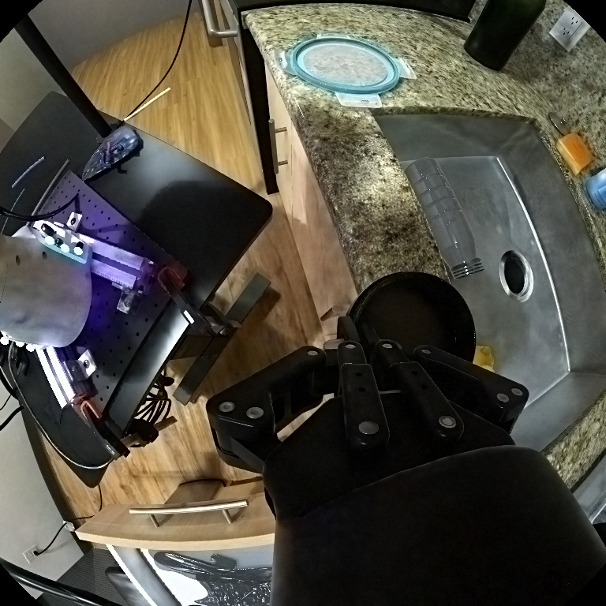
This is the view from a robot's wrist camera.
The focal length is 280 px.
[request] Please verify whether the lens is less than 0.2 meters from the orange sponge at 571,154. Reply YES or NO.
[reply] NO
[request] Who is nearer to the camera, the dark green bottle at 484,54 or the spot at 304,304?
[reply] The dark green bottle at 484,54 is nearer the lens.
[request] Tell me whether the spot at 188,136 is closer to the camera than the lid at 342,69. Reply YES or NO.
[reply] NO
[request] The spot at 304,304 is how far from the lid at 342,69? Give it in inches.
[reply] That's roughly 34.9 inches.
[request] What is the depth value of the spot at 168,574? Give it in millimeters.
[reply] 297 millimeters, roughly.
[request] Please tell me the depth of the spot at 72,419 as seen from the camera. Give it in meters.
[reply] It's 0.327 meters away.
